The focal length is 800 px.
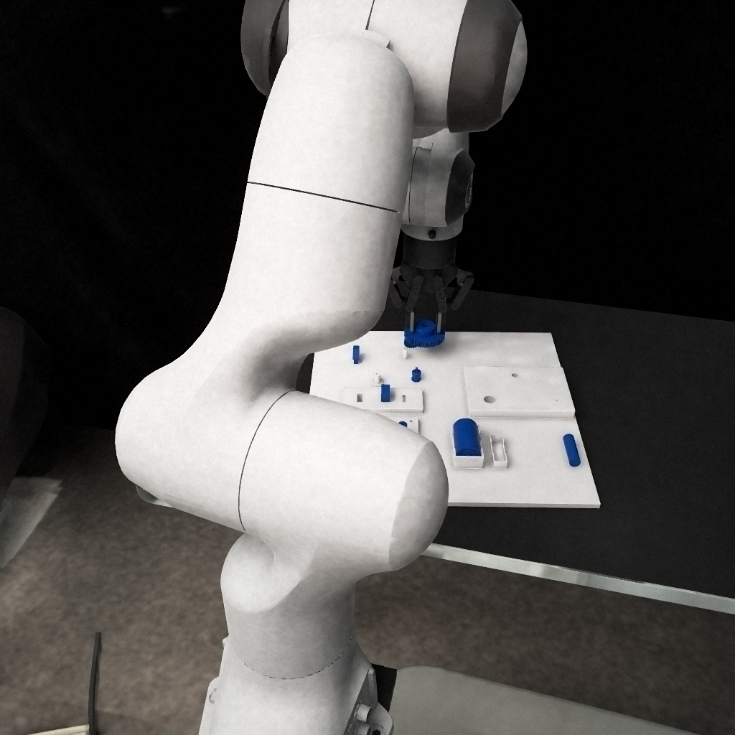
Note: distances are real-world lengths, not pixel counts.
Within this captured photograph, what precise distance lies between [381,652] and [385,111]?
4.758 ft

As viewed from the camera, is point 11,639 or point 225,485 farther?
point 11,639

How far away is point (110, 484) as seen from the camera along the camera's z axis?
2144 millimetres

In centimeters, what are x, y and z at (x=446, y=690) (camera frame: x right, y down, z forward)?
(13.3, 54.5, 135.9)

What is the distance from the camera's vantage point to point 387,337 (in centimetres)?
130.8

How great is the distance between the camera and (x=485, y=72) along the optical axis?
56.3 centimetres

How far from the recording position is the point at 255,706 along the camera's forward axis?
2.232 ft

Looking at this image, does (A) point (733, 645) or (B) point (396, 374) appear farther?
(A) point (733, 645)

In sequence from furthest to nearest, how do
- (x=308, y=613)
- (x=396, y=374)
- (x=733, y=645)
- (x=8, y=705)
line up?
1. (x=733, y=645)
2. (x=8, y=705)
3. (x=396, y=374)
4. (x=308, y=613)

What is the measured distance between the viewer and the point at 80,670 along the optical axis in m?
1.702

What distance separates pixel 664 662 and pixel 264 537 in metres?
1.445

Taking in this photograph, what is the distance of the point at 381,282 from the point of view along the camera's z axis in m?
0.545

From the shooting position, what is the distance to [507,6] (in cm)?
56.9

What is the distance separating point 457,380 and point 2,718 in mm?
1176

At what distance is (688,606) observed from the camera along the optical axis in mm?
1830

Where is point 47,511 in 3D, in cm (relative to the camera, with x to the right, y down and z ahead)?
(-82.1, 36.9, 206.5)

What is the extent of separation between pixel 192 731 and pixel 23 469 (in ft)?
3.103

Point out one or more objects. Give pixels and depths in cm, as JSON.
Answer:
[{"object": "thick blue cylinder", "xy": [465, 426], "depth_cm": 108.1}, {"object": "large blue gear", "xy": [421, 329], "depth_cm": 122.4}]
